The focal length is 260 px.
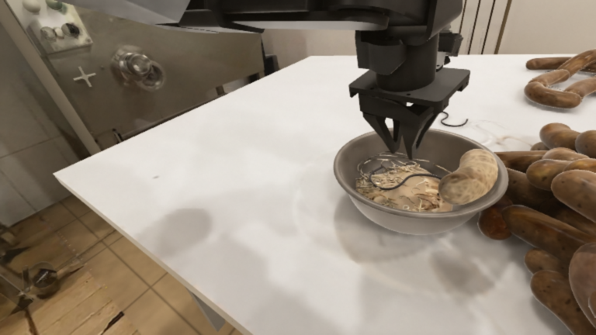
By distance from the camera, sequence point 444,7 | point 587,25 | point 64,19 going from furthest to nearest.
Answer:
1. point 587,25
2. point 64,19
3. point 444,7

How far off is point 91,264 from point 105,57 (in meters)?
1.029

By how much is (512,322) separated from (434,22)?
25.8 cm

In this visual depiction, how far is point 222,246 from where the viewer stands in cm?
34.1

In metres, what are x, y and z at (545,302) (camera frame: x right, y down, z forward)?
(0.207, 0.113, 0.218)

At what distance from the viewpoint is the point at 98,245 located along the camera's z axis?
1.450 metres

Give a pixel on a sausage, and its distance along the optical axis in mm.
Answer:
(559,101), 496 mm

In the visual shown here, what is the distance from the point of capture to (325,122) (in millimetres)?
610

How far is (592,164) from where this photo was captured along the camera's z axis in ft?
0.734

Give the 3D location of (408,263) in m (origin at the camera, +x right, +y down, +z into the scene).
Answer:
(0.121, 0.104, 0.284)

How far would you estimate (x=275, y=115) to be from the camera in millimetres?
689

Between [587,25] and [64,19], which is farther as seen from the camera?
[587,25]

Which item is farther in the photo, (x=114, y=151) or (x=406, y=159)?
(x=114, y=151)

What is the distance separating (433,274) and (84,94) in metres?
1.512

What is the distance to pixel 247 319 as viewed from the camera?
0.258 m

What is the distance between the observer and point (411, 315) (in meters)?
0.241

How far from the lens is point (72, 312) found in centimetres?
112.5

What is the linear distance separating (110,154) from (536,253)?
790 mm
